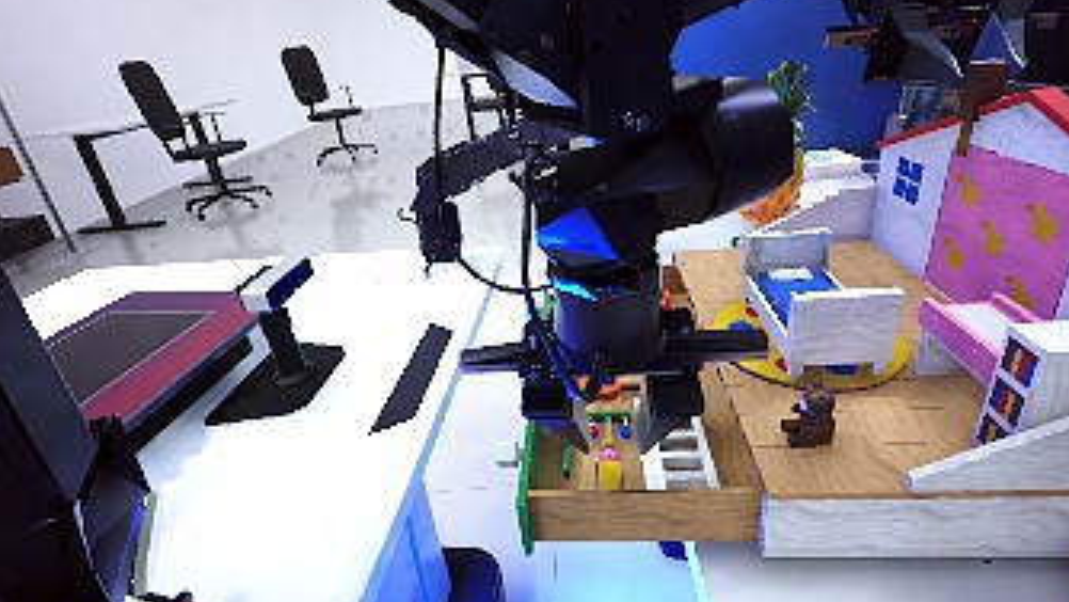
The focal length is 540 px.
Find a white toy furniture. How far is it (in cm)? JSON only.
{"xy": [1044, 389], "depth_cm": 25.9}
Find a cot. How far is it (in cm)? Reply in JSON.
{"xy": [824, 312], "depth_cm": 33.9}
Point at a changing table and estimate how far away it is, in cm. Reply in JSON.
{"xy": [968, 321], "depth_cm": 32.8}
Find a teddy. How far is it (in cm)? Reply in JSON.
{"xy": [817, 417], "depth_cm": 30.7}
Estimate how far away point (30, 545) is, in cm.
17.6
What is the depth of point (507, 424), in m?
1.58
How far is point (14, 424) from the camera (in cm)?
17.0
